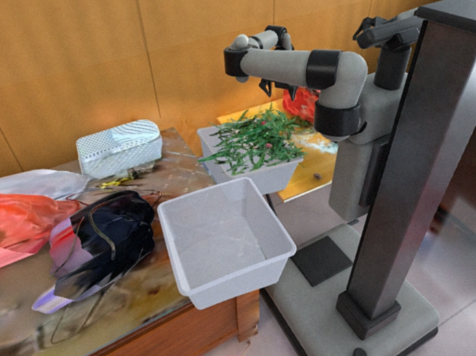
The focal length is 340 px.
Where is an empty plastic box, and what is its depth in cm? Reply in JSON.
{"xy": [214, 247], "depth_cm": 101.6}
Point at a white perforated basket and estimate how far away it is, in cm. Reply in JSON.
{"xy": [109, 152], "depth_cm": 127.5}
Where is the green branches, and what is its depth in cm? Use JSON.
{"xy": [272, 141], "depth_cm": 116.6}
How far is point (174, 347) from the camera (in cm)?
108.7
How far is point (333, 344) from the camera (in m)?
1.096
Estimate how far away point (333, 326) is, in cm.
114.1
